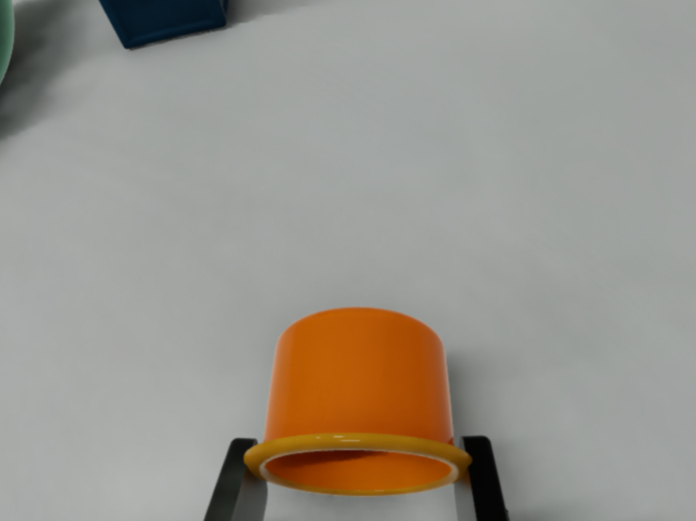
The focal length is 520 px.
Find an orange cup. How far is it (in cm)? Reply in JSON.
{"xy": [365, 425], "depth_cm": 9.5}
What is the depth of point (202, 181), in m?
0.185
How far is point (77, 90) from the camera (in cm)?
20.2
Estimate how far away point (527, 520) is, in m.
0.152
